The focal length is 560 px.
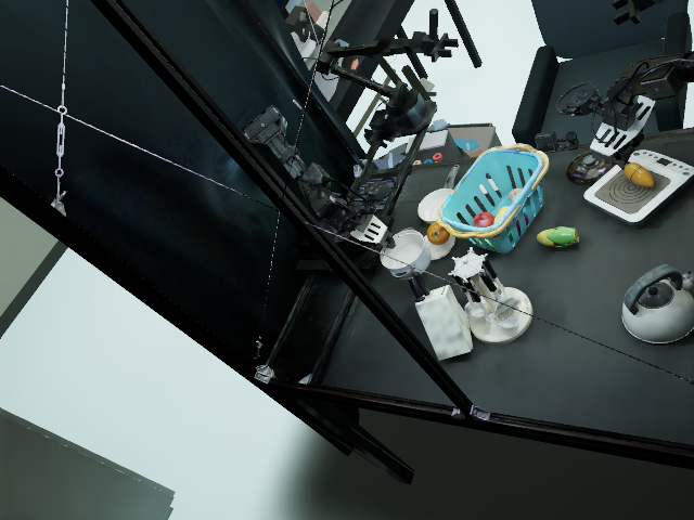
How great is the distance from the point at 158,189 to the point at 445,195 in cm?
74.9

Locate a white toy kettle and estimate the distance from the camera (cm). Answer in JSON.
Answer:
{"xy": [671, 332], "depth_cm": 98.6}

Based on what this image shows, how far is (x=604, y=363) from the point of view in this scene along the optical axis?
1.049 meters

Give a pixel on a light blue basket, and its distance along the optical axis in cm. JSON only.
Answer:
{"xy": [490, 165], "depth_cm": 139.5}

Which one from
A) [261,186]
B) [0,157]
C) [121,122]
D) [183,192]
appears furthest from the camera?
[183,192]

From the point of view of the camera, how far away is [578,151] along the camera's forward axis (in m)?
1.408

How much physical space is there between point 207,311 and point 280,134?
457 millimetres

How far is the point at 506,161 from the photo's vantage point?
137.0cm

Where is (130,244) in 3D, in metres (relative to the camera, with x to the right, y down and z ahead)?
(-0.463, -0.034, 1.206)

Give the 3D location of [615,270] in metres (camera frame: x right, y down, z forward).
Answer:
(0.549, 0.021, 1.154)

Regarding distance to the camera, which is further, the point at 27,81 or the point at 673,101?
the point at 673,101

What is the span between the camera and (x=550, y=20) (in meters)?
1.960

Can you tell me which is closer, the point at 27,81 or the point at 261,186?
the point at 261,186

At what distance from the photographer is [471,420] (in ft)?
3.648

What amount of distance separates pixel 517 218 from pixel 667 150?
0.367 metres

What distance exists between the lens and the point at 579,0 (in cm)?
187.0

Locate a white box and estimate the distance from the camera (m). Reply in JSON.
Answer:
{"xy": [448, 319], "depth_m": 1.181}

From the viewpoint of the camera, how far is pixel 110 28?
118.7 cm

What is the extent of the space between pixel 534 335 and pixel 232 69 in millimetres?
968

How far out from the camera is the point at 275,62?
5.181ft
